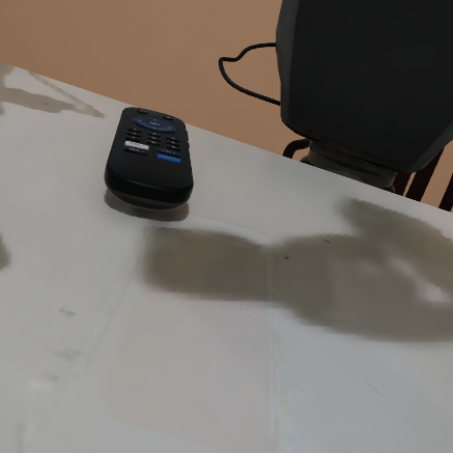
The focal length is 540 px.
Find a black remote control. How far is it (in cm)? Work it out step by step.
Location: (142, 151)
Endpoints: (110, 150), (191, 170)
Apparent size = sqrt((191 - 110)^2 + (170 - 150)^2) = 83 px
Physical size ≈ 4.2 cm
Depth = focal length * physical size / apparent size = 540 * 4.2 / 83 = 27.3 cm
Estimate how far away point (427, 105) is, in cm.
41.6
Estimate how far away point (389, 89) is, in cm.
41.9
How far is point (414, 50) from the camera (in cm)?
39.8
